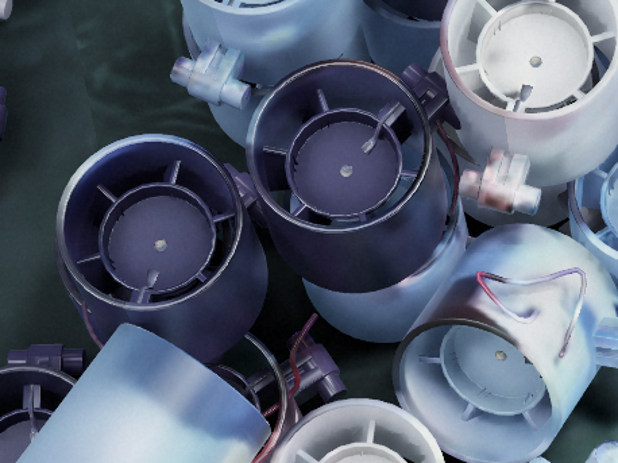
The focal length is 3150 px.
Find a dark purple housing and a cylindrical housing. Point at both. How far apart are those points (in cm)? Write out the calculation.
Dark purple housing: at (336, 158), depth ~ 95.9 cm
Cylindrical housing: at (157, 424), depth ~ 91.4 cm
Offset in the image plane ~ 9.4 cm
Depth offset = 95.9 - 91.4 = 4.5 cm
Total distance = sqrt(offset in the image plane**2 + depth offset**2) = sqrt(9.4**2 + 4.5**2) = 10.4 cm
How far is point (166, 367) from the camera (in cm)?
91.9
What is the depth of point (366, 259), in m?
0.95
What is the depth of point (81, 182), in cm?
94.2
